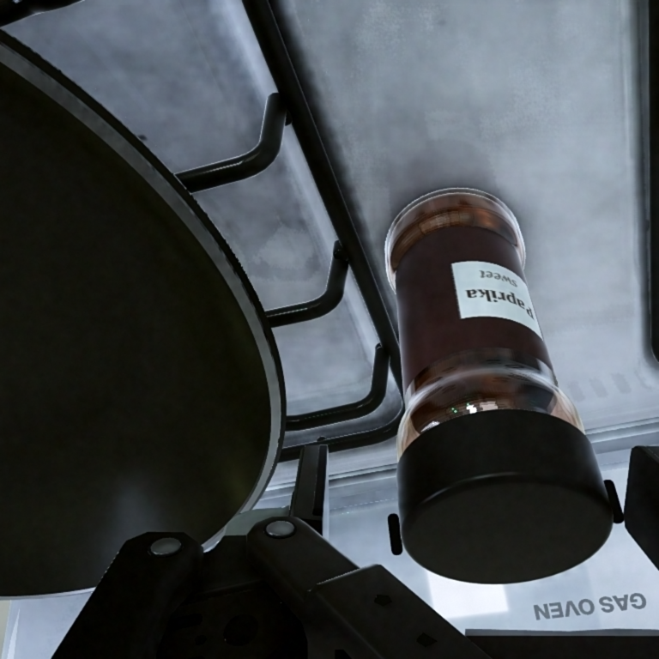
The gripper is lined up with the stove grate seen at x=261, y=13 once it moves 5.6 centimetres left and 11.7 centimetres up.
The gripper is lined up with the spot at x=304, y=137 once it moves 4.5 centimetres left and 8.4 centimetres up.
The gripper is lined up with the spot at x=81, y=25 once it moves 11.9 centimetres left and 12.0 centimetres up.
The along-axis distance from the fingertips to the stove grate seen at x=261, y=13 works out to 4.9 centimetres.
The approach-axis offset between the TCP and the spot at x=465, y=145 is 7.0 centimetres.
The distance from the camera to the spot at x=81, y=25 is 21.8 centimetres.
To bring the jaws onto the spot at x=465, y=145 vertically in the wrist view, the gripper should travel 8.1 centimetres up.
